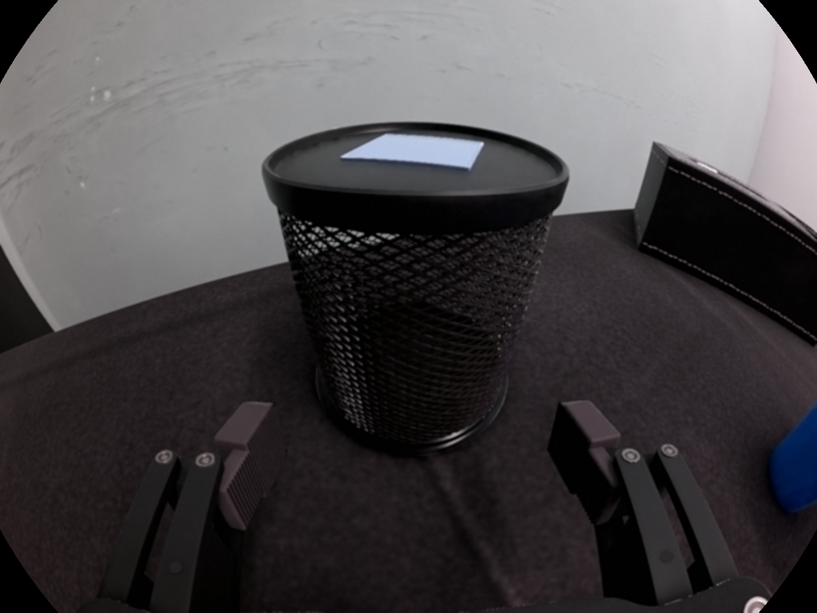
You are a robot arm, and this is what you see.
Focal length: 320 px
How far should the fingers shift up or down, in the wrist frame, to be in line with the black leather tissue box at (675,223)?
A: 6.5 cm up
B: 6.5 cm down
A
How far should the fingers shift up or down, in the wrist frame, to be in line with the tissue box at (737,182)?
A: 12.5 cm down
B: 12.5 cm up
B
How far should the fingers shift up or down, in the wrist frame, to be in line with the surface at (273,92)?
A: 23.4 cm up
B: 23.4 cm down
A
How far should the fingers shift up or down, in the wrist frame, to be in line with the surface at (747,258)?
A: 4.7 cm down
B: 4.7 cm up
B
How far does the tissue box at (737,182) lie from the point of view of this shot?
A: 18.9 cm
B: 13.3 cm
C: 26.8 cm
A
